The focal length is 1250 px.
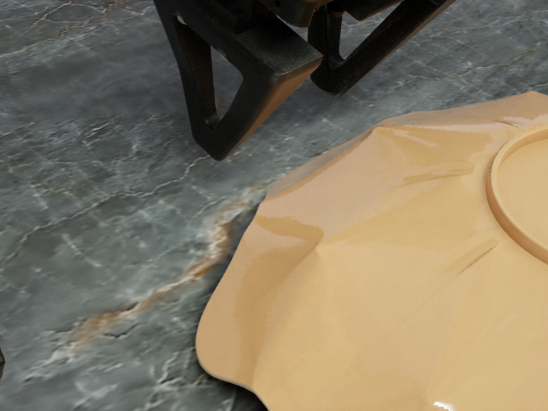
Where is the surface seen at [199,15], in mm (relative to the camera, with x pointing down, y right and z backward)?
(-61, -24, -401)

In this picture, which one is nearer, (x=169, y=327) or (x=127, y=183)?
(x=169, y=327)

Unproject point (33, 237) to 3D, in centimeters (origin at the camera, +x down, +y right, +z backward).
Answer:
(1.2, -8.8, -45.8)

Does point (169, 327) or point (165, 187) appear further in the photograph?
point (165, 187)

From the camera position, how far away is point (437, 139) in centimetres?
42.2

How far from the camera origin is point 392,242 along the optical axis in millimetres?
385

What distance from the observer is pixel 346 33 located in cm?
58.3

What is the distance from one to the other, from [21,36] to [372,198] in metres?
0.224

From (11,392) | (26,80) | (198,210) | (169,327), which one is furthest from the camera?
(26,80)

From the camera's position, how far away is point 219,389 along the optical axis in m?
0.408

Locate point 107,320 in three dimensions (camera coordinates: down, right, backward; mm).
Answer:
(40, -57, -429)

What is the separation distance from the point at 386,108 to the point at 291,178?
0.082m

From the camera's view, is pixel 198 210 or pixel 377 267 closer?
pixel 377 267

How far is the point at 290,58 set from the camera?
0.393 meters

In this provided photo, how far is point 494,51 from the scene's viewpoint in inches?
22.84

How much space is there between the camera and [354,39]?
0.579 metres

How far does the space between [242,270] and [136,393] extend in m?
0.055

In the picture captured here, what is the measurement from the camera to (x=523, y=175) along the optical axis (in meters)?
0.397

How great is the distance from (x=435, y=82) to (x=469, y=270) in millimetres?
203

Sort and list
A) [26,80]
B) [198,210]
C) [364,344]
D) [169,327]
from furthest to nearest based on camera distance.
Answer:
[26,80], [198,210], [169,327], [364,344]

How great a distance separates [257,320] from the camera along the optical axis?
1.319ft

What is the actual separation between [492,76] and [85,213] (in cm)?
20.3

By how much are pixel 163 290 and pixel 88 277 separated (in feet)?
0.090
